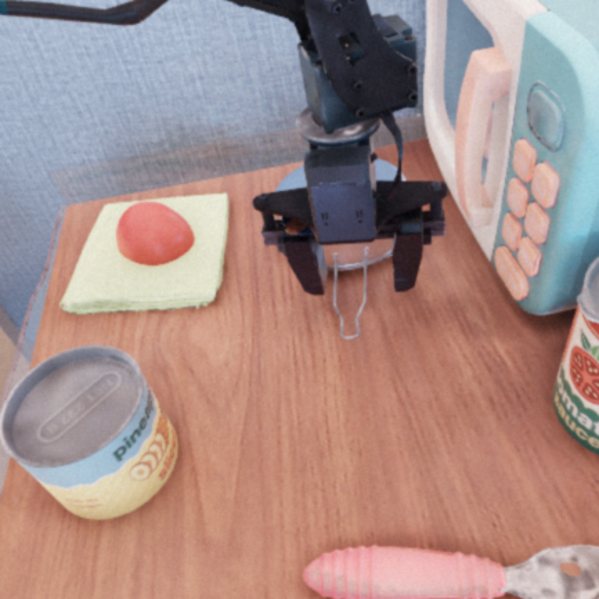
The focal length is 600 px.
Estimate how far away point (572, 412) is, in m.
0.283
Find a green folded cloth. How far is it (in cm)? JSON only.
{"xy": [195, 285], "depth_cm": 38.5}
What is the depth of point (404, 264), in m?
0.328
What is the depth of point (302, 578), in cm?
26.3
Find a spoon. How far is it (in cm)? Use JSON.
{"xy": [576, 598], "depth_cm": 24.5}
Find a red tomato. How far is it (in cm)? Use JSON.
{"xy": [165, 241], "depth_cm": 39.6}
